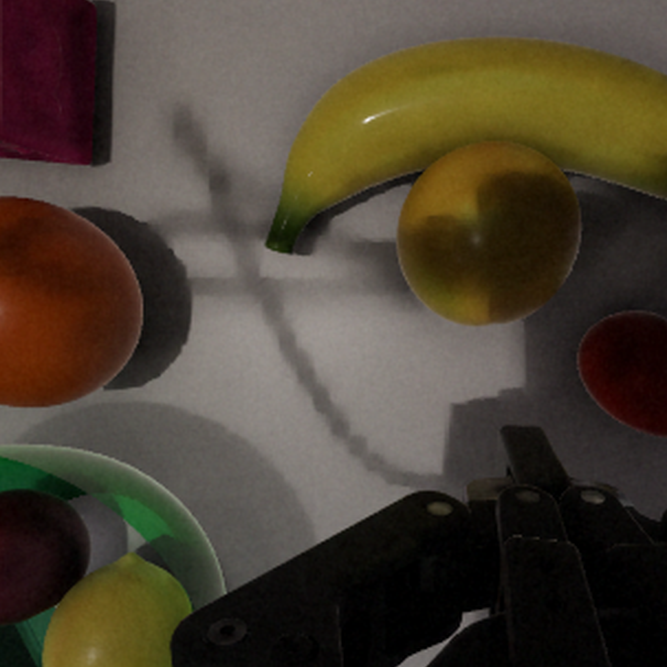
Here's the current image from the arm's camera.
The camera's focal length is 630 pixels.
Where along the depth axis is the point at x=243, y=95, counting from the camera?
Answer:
Estimated at 25.4 cm.
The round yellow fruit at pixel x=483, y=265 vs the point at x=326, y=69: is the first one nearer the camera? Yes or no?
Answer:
yes
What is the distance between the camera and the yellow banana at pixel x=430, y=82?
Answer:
The depth is 20.7 cm.
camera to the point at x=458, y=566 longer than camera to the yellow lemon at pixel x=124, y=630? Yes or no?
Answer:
no
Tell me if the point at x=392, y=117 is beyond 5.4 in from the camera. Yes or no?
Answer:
yes
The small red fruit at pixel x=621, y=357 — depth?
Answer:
20.3 cm or so.
